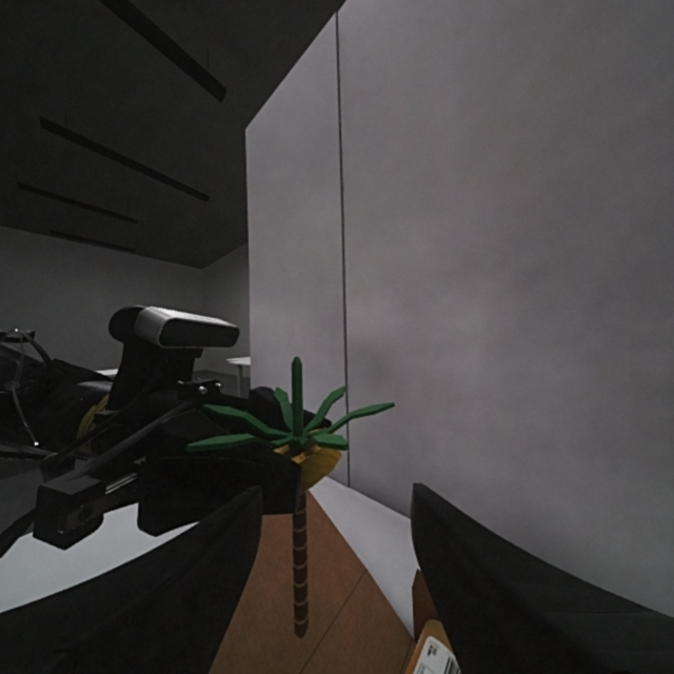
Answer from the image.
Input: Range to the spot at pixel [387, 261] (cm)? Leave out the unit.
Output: 39.0
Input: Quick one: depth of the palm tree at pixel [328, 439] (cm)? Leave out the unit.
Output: 9.0
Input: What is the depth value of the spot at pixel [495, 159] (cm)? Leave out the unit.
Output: 28.4
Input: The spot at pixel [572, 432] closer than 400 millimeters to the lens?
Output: Yes
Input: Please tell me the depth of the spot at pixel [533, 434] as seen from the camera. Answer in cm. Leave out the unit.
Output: 26.6
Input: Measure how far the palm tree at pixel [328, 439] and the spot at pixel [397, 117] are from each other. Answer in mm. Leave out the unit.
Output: 538
